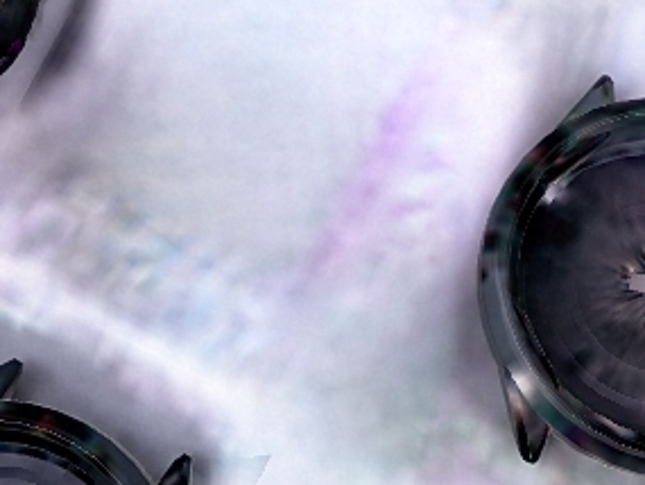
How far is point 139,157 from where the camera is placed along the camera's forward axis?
0.145 metres

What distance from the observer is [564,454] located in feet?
0.452

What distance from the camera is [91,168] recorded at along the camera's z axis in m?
0.145

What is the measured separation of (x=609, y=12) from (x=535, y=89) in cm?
1.5

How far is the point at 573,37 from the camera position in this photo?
5.65 inches

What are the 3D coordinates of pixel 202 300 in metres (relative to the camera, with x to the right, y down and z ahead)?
(-0.015, 0.007, 0.137)

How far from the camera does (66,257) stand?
0.135 metres

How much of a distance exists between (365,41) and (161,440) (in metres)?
0.058

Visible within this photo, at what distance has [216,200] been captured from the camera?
14.5 cm

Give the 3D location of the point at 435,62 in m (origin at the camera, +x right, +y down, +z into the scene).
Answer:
(0.015, -0.024, 0.148)

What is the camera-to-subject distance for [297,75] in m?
0.148

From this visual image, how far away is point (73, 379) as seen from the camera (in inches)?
5.52

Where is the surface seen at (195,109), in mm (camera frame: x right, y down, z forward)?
(-17, -17, 147)

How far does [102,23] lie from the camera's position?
0.144 m
